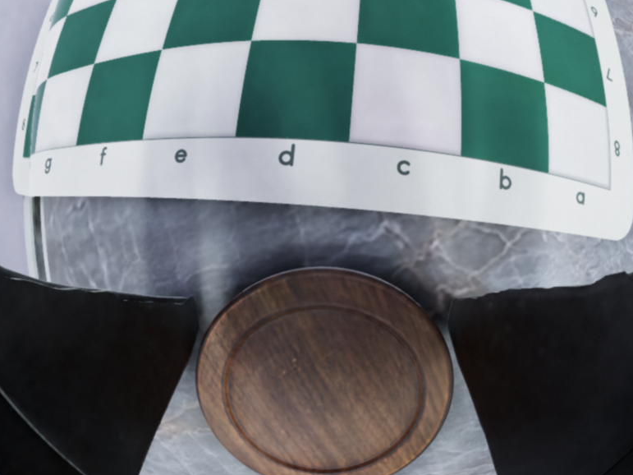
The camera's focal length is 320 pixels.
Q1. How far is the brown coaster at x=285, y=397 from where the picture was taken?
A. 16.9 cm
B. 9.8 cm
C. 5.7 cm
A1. B

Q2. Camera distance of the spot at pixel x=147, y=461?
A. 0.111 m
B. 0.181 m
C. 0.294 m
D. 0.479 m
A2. A

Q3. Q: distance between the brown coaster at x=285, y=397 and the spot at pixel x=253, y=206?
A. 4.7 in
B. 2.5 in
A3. B

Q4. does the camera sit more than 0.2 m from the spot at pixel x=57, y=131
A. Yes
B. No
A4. B

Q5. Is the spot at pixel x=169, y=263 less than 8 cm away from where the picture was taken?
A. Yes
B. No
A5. B

